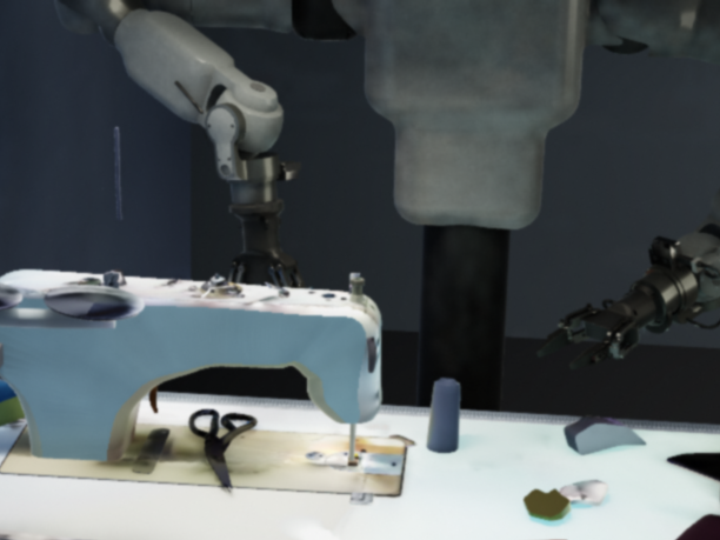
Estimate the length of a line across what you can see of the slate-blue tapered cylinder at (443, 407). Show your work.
Physical span ≈ 10.1 cm
Edge pixels: (441, 452), (446, 377)
Apparent span = sqrt((446 - 441)^2 + (452 - 377)^2) = 75 px
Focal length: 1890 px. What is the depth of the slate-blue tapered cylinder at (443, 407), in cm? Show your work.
Depth = focal length * physical span / apparent span = 1890 * 10.1 / 75 = 254.5 cm
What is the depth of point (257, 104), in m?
2.505
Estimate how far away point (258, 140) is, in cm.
251.6
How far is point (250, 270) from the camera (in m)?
2.585
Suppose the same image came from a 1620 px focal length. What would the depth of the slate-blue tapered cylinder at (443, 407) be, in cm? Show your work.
Depth = focal length * physical span / apparent span = 1620 * 10.1 / 75 = 218.2 cm
